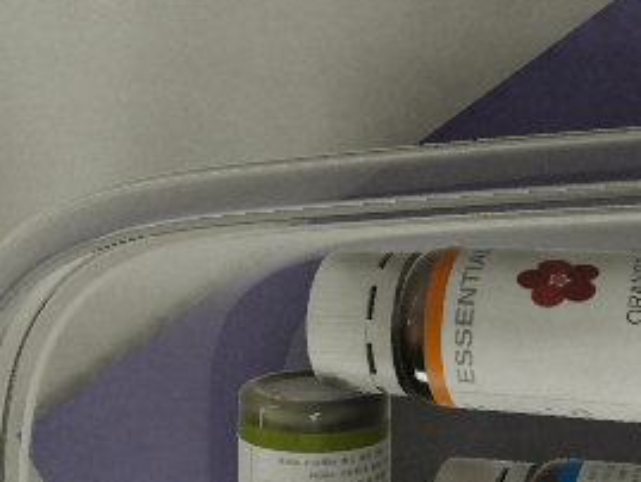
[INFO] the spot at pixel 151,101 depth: 23 centimeters.
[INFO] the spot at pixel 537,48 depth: 20 centimeters.
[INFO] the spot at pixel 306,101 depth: 22 centimeters.
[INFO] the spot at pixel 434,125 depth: 21 centimeters.
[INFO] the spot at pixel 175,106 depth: 23 centimeters.
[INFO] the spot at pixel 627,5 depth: 19 centimeters.
